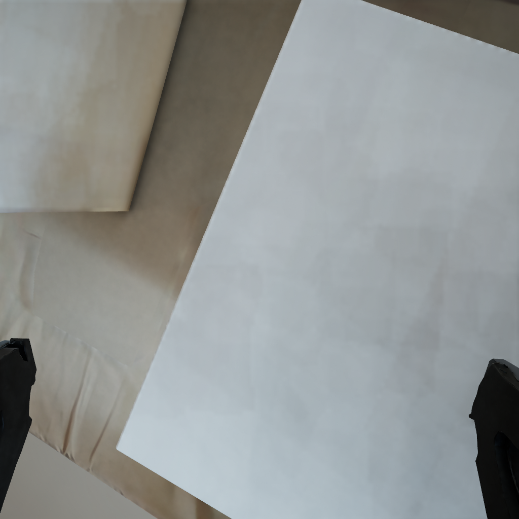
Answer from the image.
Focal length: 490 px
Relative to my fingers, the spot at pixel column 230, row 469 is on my left.
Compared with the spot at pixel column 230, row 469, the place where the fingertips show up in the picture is higher.
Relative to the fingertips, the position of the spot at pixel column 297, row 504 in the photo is lower.
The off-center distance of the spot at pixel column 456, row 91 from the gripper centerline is 7.2cm to the right.
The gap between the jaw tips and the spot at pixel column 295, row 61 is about 15.0cm.
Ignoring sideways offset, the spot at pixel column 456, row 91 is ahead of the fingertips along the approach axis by 12.4cm.
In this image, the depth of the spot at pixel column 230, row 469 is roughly 22.9cm.
